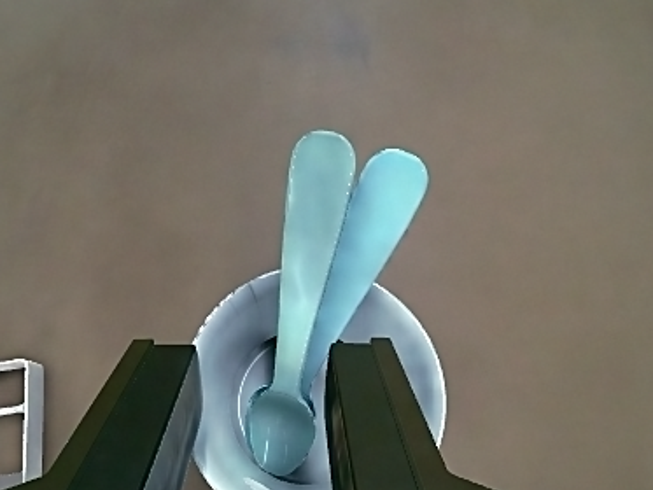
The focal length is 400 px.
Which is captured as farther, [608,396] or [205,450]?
[608,396]

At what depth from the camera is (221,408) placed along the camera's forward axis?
0.573 ft

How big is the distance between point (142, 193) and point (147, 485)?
0.239 metres

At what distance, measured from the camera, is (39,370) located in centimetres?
19.8

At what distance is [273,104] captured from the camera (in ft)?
0.999

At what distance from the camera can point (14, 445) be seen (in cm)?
18.4

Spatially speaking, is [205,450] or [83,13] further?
[83,13]

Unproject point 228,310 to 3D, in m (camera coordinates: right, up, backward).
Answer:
(-0.039, -0.026, -0.146)

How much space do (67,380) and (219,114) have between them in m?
0.205

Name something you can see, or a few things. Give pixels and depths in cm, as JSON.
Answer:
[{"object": "blue spoon", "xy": [368, 245], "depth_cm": 14.5}]

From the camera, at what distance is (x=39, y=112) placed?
0.283 m

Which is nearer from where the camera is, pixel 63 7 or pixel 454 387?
pixel 454 387

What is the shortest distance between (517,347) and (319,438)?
0.419ft

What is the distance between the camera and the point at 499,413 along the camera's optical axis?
21.9 centimetres

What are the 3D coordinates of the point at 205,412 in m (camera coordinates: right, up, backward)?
(-0.048, -0.065, -0.141)

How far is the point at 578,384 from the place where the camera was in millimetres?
232

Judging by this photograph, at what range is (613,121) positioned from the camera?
1.057ft

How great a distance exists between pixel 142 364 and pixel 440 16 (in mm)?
366
